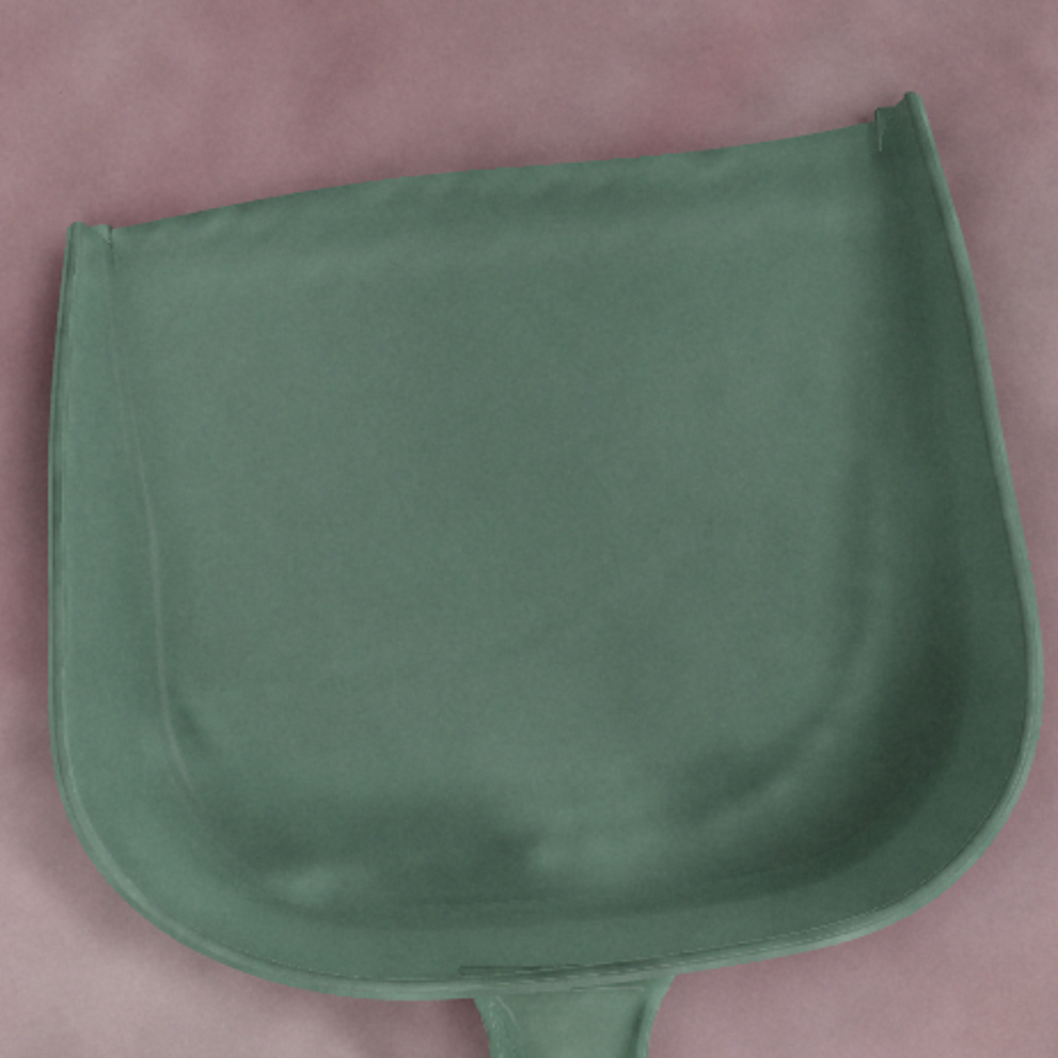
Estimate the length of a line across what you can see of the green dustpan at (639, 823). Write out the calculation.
Physical size ≈ 12.6 cm
Endpoints: (128, 904), (1032, 762)
Size in pixels = √((1032 - 128)² + (904 - 762)²) = 915 px
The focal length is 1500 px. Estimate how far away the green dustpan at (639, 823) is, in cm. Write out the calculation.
Depth = focal length · physical size / size in pixels = 1500 · 12.6 / 915 = 20.7 cm
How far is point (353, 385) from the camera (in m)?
0.23
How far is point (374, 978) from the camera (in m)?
0.20
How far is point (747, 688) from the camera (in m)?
0.22
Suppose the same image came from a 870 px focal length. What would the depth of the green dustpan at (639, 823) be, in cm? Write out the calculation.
Depth = focal length · physical size / size in pixels = 870 · 12.6 / 915 = 12.0 cm
